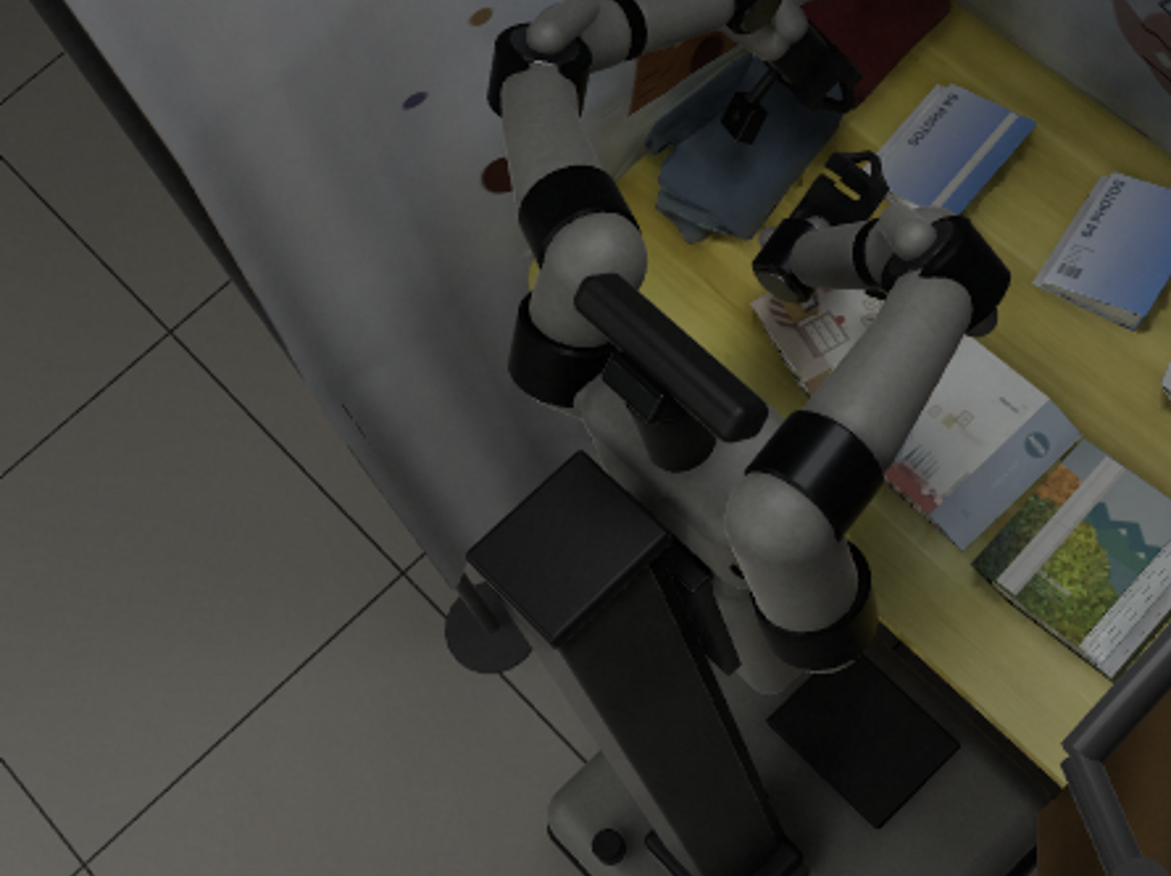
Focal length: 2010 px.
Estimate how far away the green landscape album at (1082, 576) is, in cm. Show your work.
Real size: about 18.3 cm
Endpoints: (1039, 627), (1157, 489)
Apparent size = sqrt((1157 - 1039)^2 + (627 - 489)^2) = 182 px
Distance = focal length * real size / apparent size = 2010 * 18.3 / 182 = 202.1 cm
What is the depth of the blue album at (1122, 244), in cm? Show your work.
Real size: about 15.6 cm
Endpoints: (1084, 307), (1158, 187)
Apparent size = sqrt((1158 - 1084)^2 + (307 - 187)^2) = 141 px
Distance = focal length * real size / apparent size = 2010 * 15.6 / 141 = 222.4 cm
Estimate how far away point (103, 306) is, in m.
3.239
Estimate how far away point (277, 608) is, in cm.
294.7
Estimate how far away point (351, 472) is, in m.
3.029
